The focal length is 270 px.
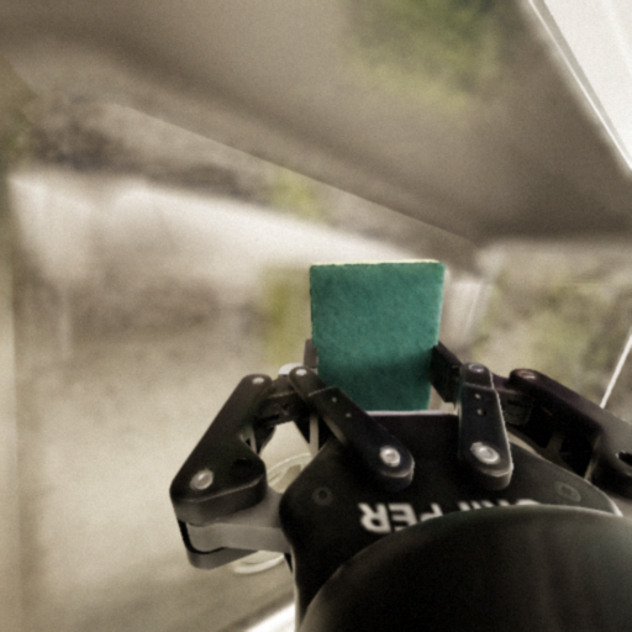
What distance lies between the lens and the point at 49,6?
0.072 m

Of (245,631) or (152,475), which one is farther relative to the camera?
(245,631)

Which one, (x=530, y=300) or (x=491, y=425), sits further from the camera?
(x=530, y=300)

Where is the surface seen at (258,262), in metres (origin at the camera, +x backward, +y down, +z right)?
(-0.165, -0.033, -0.035)

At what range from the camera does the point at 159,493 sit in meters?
0.174

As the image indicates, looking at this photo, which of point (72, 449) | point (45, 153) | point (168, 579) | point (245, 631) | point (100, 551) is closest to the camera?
point (45, 153)

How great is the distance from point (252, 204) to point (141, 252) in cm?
6.2

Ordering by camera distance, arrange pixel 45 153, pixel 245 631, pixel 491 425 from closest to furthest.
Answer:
pixel 491 425
pixel 45 153
pixel 245 631

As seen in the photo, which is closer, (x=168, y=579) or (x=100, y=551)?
(x=100, y=551)

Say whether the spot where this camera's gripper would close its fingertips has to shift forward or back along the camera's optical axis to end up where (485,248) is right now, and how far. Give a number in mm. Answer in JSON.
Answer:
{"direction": "forward", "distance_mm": 81}

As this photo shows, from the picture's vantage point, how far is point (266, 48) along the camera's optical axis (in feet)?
0.257

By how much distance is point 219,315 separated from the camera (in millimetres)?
162

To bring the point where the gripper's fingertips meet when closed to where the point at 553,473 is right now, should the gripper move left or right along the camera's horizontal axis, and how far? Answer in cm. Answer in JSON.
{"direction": "right", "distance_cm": 3.2}

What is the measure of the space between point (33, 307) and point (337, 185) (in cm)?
15.7

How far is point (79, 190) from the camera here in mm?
115

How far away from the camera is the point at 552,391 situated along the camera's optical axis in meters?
0.103

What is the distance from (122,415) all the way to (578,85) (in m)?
0.226

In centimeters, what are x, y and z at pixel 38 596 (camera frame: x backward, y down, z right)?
(-14.3, 14.8, -14.6)

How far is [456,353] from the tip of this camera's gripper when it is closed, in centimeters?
16.3

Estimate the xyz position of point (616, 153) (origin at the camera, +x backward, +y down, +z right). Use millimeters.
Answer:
(-101, -61, 112)

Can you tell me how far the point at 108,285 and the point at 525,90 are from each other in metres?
0.176

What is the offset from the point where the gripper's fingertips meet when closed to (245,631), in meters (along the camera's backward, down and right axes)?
(-0.067, 0.258, -0.095)

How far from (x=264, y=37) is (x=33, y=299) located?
0.423 feet

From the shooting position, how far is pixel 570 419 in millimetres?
94

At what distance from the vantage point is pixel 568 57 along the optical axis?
2.70 inches

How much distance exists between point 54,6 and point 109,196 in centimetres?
6.2

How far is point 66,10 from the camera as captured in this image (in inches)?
2.89
